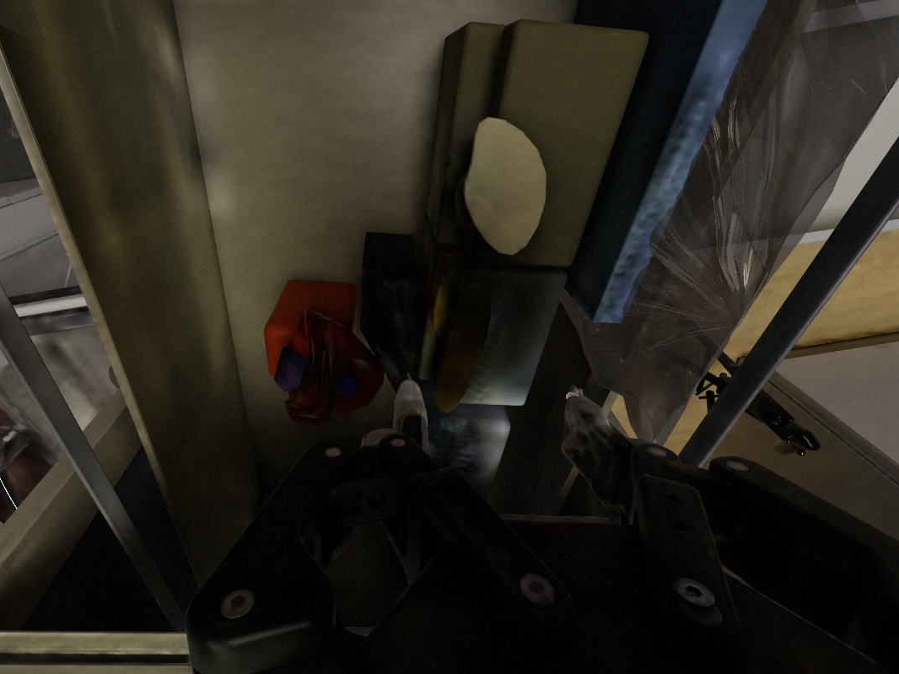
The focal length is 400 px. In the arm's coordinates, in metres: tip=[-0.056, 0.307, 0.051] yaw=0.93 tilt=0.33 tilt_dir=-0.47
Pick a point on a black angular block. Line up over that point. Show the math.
Black angular block: at (382, 329)
Spot straight below the gripper: (445, 268)
Gap right in the picture ≈ -0.048 m
Gap up in the picture ≈ -0.047 m
Picture right, in the arm's axes = (cos(yaw), sin(yaw)) = (cos(0.93), sin(0.93)) = (0.598, 0.802)
Picture up, in the arm's axes = (-sin(yaw), cos(yaw)) = (-0.802, 0.598)
Move = gap right × picture right + gap up × picture up = -0.048 × (0.598, 0.802) + (-0.047) × (-0.802, 0.598) = (0.009, -0.067) m
Goal = tip + move = (-0.056, 0.307) + (0.009, -0.067) = (-0.047, 0.240) m
Distance to move = √(0.009² + (-0.067)²) = 0.068 m
Lined up before moving (within 0.02 m)? 0.068 ≥ 0.02, so no
